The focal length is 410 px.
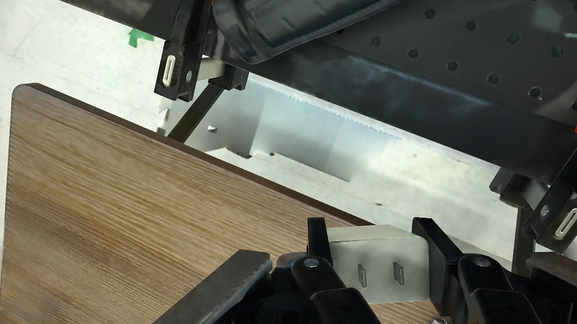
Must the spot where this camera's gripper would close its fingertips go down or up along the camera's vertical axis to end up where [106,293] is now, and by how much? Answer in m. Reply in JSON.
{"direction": "down", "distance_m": 0.103}

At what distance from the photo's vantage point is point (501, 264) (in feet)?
3.337

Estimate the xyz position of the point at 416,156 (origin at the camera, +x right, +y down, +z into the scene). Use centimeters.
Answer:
(31.3, -1.3, 99.6)

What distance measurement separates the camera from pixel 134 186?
369 millimetres

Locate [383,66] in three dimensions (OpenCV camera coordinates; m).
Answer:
(0.064, -0.065, 0.277)

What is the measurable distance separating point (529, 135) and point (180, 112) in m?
0.988

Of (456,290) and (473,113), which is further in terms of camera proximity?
(473,113)

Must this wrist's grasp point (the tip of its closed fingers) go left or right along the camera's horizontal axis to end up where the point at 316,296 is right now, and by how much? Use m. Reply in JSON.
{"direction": "left", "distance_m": 0.025}

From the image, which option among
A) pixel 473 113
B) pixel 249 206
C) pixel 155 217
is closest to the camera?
pixel 473 113

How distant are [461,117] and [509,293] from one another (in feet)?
0.640

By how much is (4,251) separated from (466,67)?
0.483m

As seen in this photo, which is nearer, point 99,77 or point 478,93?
point 478,93

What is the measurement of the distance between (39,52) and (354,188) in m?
0.992

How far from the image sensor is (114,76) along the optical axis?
115.5 centimetres

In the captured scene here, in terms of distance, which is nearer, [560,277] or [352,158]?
[560,277]

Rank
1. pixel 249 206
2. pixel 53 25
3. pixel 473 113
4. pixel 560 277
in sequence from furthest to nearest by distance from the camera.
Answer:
pixel 53 25
pixel 249 206
pixel 473 113
pixel 560 277

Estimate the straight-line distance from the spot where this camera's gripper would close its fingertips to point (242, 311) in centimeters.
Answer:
7.3

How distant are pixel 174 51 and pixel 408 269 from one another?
0.663 ft

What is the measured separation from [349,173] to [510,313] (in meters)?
0.968

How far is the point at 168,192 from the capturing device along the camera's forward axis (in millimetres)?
361

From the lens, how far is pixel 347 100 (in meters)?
0.290

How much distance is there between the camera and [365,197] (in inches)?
41.74

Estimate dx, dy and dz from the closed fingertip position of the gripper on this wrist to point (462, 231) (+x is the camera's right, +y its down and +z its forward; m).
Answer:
(0.403, 0.141, 0.849)

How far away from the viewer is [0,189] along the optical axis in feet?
4.593

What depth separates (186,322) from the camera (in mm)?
89

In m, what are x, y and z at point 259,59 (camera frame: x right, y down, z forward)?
(-0.018, -0.064, 0.254)

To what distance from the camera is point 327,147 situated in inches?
41.31
